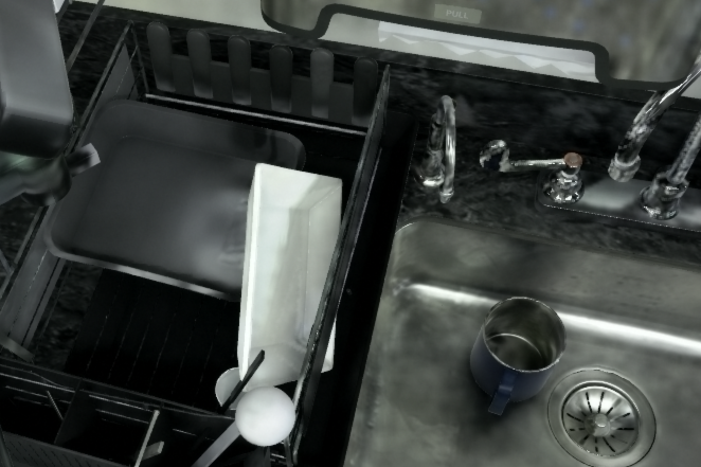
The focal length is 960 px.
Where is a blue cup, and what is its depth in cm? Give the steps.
Position in the image: (515, 371)
Edge pixels: (489, 393), (543, 302)
Size in the image = √((543 - 489)² + (393 - 302)²) = 106 px
Physical size ≈ 12.2 cm
Depth = focal length × physical size / size in the image = 960 × 12.2 / 106 = 110.5 cm
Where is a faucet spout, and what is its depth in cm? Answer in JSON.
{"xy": [640, 129], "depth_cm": 77.6}
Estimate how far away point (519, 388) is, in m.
1.04
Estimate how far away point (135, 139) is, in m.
0.98
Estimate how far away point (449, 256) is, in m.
1.11
